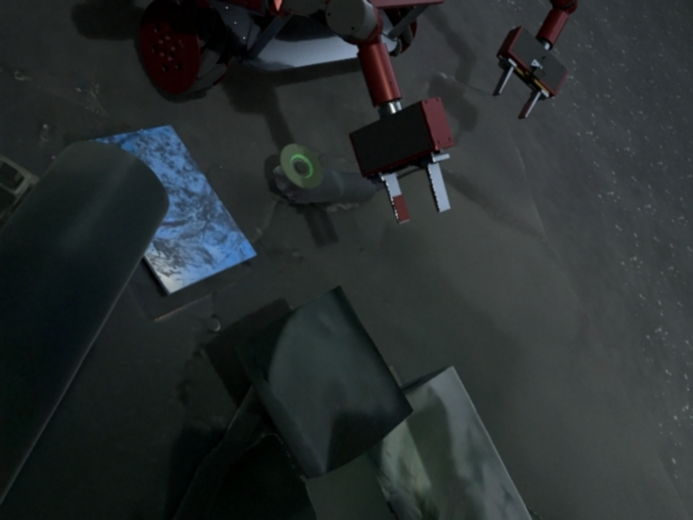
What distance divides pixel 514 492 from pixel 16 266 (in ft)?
2.699

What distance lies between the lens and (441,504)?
3.582 feet

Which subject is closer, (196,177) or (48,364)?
(48,364)

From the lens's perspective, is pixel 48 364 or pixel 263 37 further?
pixel 263 37

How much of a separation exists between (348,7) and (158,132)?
0.500 meters

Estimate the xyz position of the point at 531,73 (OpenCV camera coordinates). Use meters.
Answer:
(0.406, -0.408, 1.518)

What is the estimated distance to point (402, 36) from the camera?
1737 mm

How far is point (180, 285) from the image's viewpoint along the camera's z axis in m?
1.148

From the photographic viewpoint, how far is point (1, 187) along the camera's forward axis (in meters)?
0.918

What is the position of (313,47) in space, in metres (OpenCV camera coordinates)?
(-0.069, -0.447, 1.459)

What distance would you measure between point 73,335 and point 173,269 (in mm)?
419

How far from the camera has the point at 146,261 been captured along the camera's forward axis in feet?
3.744

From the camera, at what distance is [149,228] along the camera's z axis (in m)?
0.871

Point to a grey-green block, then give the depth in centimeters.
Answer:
(336, 366), 100.2 centimeters

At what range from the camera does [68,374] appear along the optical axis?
2.433 feet

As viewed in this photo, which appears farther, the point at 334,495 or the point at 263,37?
the point at 263,37

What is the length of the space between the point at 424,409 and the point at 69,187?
623 millimetres

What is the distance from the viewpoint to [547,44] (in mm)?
1566
